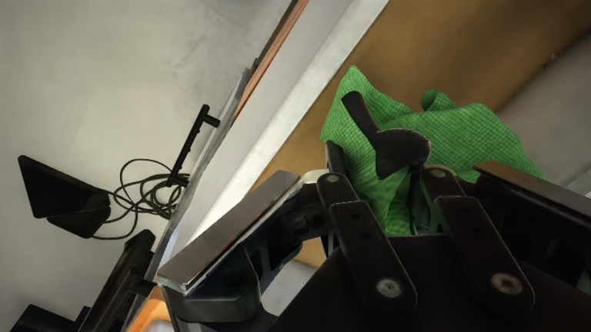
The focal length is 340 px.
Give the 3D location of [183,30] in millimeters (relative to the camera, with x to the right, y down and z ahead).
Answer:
(-224, -271, 687)

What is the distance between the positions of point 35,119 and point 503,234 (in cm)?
97.7

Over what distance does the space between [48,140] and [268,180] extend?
93.6 centimetres

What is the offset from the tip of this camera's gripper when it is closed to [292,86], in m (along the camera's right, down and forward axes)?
(-0.036, -0.034, 0.000)

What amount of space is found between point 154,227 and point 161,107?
39.8 cm

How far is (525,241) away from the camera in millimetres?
120

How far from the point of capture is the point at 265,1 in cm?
65.5

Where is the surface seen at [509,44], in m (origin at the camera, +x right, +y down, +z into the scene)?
(0.146, -0.082, 0.234)

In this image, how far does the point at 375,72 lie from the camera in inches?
9.17

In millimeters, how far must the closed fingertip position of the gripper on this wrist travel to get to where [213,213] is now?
100

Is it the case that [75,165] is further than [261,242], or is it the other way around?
[75,165]

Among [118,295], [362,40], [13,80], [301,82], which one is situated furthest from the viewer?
[13,80]

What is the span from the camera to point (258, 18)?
672 millimetres

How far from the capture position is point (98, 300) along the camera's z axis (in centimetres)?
86.0

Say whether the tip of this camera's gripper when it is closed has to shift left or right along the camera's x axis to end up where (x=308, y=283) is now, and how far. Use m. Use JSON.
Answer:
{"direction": "left", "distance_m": 0.030}

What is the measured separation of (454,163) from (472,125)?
0.86 inches

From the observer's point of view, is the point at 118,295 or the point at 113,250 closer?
the point at 118,295

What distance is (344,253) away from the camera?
90 millimetres

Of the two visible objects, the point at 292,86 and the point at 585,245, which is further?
the point at 292,86

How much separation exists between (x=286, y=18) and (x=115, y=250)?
2.876 feet

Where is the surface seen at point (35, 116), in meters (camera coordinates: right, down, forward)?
(-0.609, -0.116, 0.804)

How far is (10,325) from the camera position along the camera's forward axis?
1321 millimetres

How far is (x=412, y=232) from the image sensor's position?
145 mm

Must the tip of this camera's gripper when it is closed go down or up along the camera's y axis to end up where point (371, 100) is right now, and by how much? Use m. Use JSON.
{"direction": "up", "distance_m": 0.030}

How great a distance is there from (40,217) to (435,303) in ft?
3.856

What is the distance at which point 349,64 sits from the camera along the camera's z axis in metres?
0.227

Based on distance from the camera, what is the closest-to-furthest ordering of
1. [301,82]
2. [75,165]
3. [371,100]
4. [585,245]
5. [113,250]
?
[585,245], [301,82], [371,100], [75,165], [113,250]
